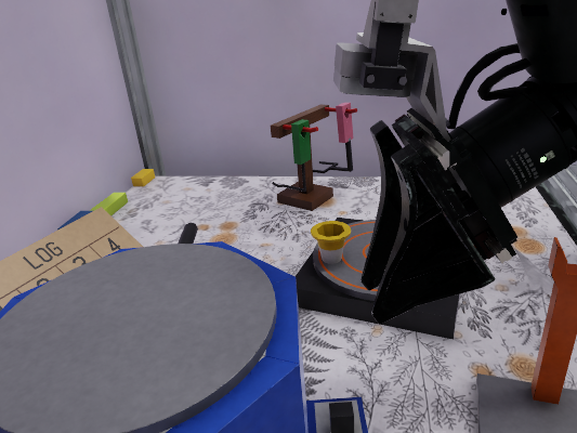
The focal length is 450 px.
Looking through the camera, the trestle @ <543, 409> is about 35.1 cm away.
Seen from the camera, the yellow-rimmed crucible @ <328, 249> lies at a depth of 50.1 cm.
In camera coordinates, the cover @ <64, 363> has a depth of 22.6 cm.
The 3D distance between the cover @ <64, 363> and the yellow-rimmed crucible @ <328, 249> comes to 31.7 cm.
Of the point at <449, 214> and the point at <103, 266>, the camera is farther from the point at <103, 266>.
In the real scene, the trestle @ <543, 409> and the point at <434, 243> are separated by 18.6 cm, point to point.
The point at <434, 243> is at a depth of 28.1 cm.
The point at <291, 389> is at a depth of 22.4 cm.
